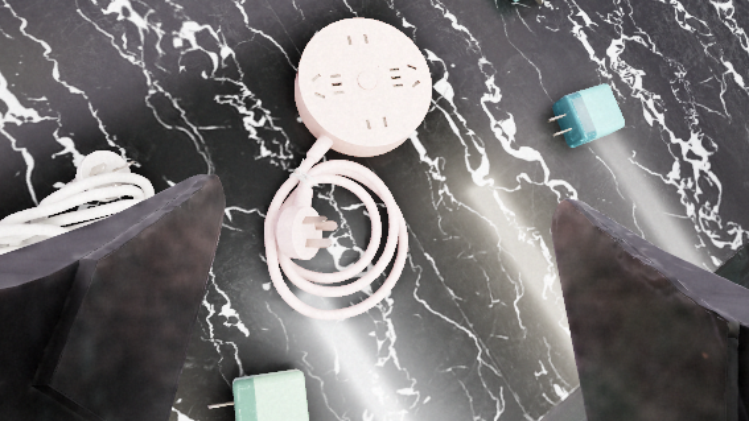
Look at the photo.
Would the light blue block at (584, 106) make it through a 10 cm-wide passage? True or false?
true
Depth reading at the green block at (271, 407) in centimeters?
38.6
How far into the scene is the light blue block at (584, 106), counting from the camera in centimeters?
49.6
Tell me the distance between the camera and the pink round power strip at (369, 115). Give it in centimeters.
44.2
